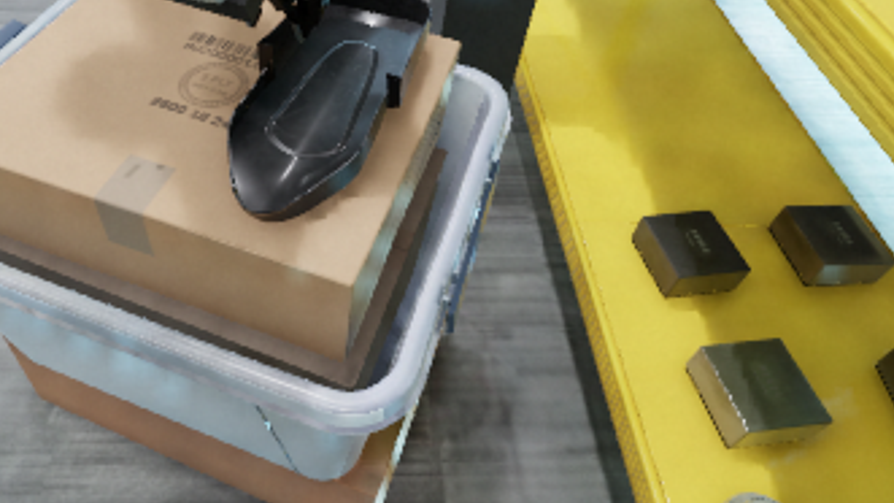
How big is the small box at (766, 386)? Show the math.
Real span ≈ 12.3 cm
Edges: (708, 416), (799, 370)
Span in pixels = √((799 - 708)² + (416 - 370)²) = 102 px
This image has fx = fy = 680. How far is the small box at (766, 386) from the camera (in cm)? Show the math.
Depth = focal length × real span / span in pixels = 680 × 12.3 / 102 = 82.0 cm
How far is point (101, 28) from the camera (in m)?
0.74
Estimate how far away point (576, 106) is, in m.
1.25
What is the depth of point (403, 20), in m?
0.75
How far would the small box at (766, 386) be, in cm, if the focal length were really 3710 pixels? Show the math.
Depth = focal length × real span / span in pixels = 3710 × 12.3 / 102 = 447.4 cm
